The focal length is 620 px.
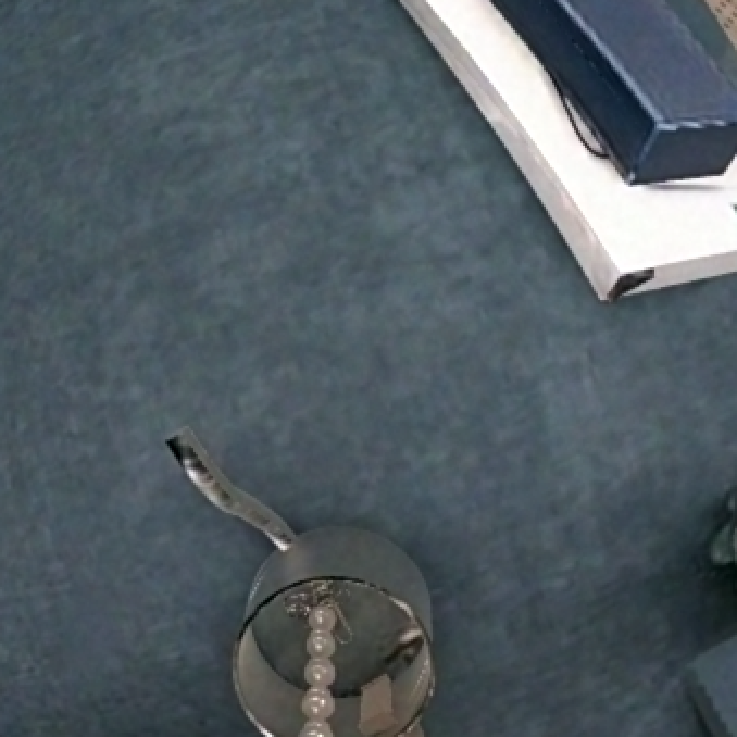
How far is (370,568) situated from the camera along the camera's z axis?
0.201 meters

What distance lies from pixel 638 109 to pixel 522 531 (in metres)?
0.186

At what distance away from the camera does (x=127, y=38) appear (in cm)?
29.0

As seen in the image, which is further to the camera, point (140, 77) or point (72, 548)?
point (140, 77)

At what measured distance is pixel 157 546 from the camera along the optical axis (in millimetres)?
254

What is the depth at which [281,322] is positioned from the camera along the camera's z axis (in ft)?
0.883

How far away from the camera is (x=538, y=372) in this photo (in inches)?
10.57

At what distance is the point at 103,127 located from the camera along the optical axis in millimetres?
282

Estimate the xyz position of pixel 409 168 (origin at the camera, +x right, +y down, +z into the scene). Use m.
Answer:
(0.020, -0.093, 0.281)

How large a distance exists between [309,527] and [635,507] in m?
0.146

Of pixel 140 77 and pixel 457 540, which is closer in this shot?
pixel 457 540

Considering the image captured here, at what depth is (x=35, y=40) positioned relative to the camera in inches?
11.42

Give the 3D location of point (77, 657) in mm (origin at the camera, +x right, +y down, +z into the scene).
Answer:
(-133, 134, 245)

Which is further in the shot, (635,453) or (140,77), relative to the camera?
(140,77)

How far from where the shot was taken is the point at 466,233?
0.909ft

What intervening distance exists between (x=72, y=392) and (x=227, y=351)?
0.248ft

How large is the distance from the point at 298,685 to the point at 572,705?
0.409 feet
